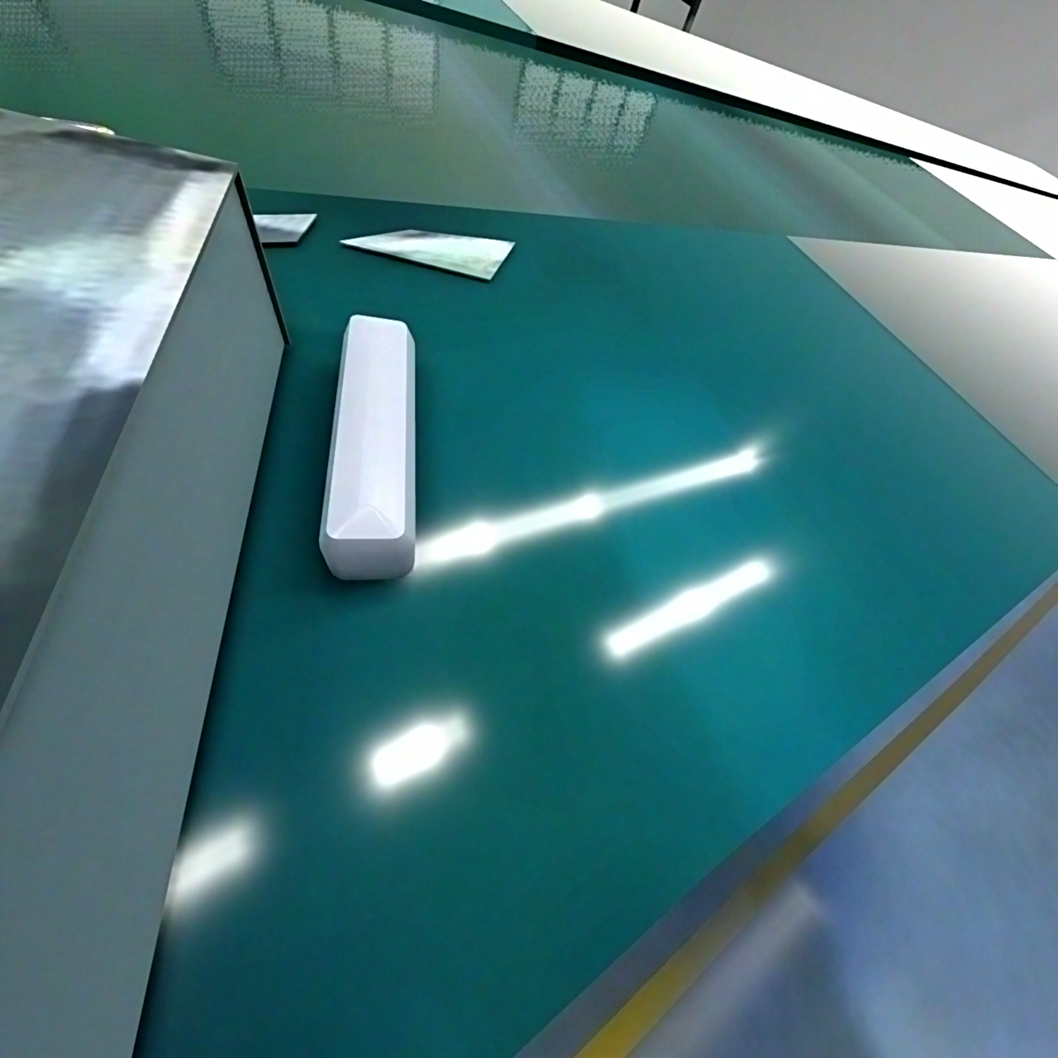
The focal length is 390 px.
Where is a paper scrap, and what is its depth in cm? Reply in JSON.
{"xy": [464, 256], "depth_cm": 22.1}
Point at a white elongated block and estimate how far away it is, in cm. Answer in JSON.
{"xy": [359, 460], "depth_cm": 11.3}
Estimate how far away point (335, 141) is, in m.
0.255
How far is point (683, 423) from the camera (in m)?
0.204
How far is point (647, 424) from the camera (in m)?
0.196
